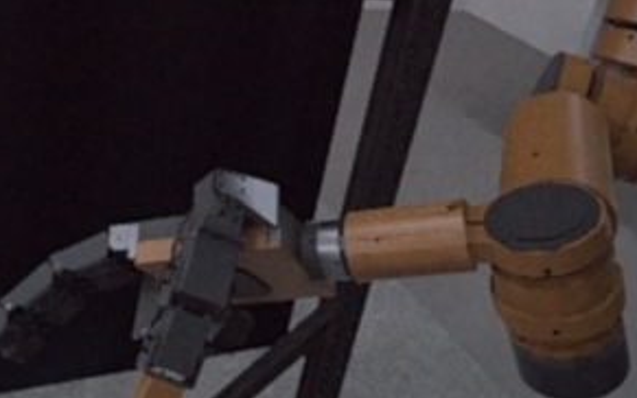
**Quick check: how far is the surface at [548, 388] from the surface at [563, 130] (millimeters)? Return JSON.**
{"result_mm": 205}

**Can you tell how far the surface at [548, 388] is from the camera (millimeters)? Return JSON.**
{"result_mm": 567}

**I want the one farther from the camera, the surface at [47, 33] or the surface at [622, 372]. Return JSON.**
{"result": "surface at [47, 33]"}

